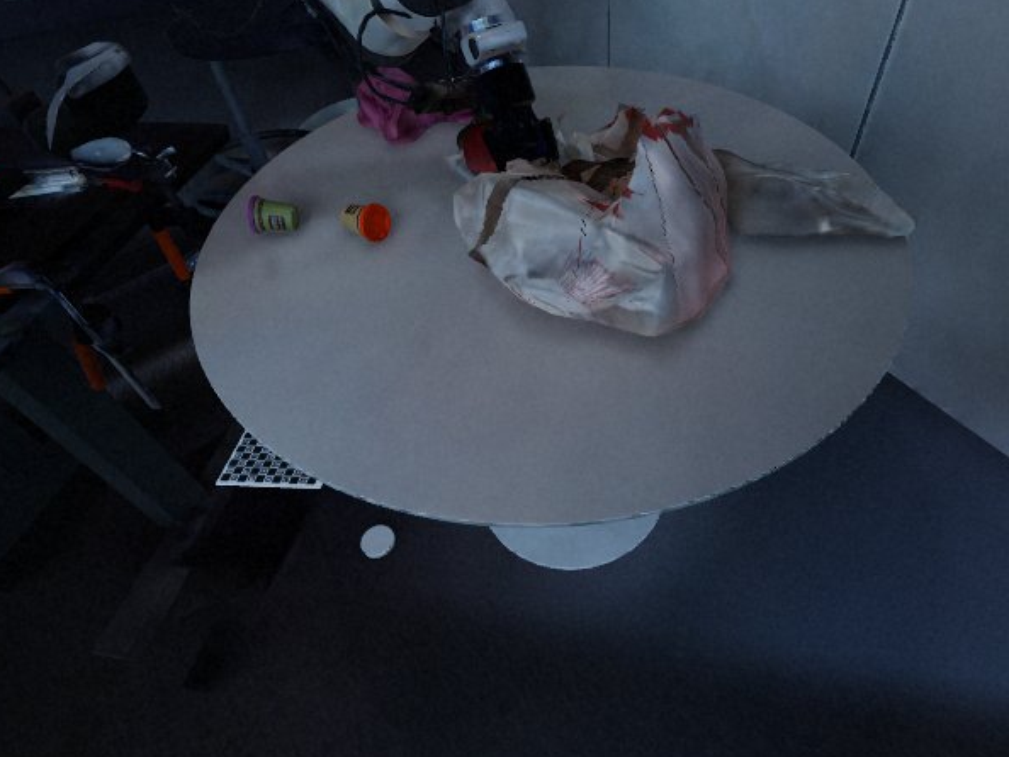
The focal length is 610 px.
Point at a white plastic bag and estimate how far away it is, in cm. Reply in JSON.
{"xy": [668, 262], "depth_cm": 67.1}
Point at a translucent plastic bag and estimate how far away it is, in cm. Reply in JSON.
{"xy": [795, 202], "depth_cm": 83.5}
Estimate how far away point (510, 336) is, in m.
0.74
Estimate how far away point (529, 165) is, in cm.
73.0
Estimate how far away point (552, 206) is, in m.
0.66
